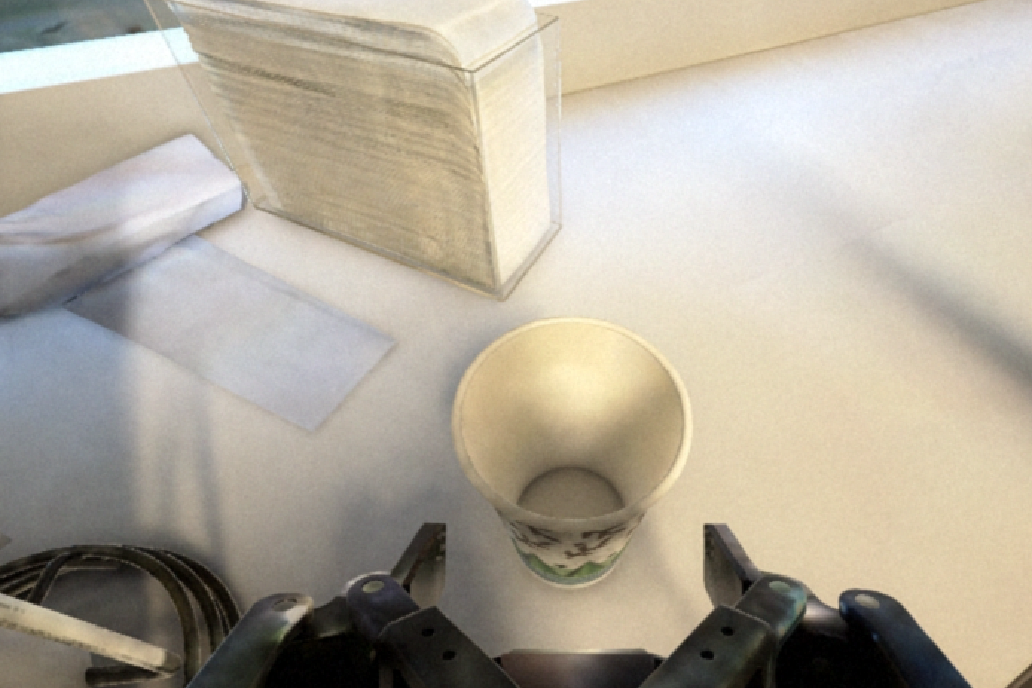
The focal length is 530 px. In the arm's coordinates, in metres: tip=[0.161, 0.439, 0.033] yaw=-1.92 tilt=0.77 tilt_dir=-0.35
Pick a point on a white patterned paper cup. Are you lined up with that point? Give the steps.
White patterned paper cup: pixel (562, 488)
Going straight down, the gripper lands at: (574, 548)
Error right in the image ≈ -0.005 m
Error up in the image ≈ 0.052 m
Image right, in the arm's axes = (cos(yaw), sin(yaw)) = (cos(-1.92), sin(-1.92)) = (-0.342, -0.940)
Image up, in the arm's axes = (-sin(yaw), cos(yaw)) = (0.940, -0.342)
Move = error right * image right + error up * image up = -0.005 * (-0.342, -0.940) + 0.052 * (0.940, -0.342) = (0.051, -0.013) m
Target = tip + move = (0.161, 0.439) + (0.051, -0.013) = (0.212, 0.426) m
Length of the move = sqrt(0.051^2 + (-0.013)^2) = 0.053 m
Lined up (within 0.02 m)? 0.053 >= 0.02, so no
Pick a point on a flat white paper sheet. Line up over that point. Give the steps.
Flat white paper sheet: pixel (226, 342)
Going straight down, the gripper lands at: (574, 548)
Error right in the image ≈ -0.234 m
Error up in the image ≈ 0.155 m
Image right, in the arm's axes = (cos(yaw), sin(yaw)) = (cos(-1.92), sin(-1.92)) = (-0.342, -0.940)
Image up, in the arm's axes = (-sin(yaw), cos(yaw)) = (0.940, -0.342)
Move = error right * image right + error up * image up = -0.234 * (-0.342, -0.940) + 0.155 * (0.940, -0.342) = (0.226, 0.167) m
Target = tip + move = (0.161, 0.439) + (0.226, 0.167) = (0.387, 0.606) m
Length of the move = sqrt(0.226^2 + 0.167^2) = 0.281 m
Lined up before the move (within 0.02 m)? 0.281 >= 0.02, so no
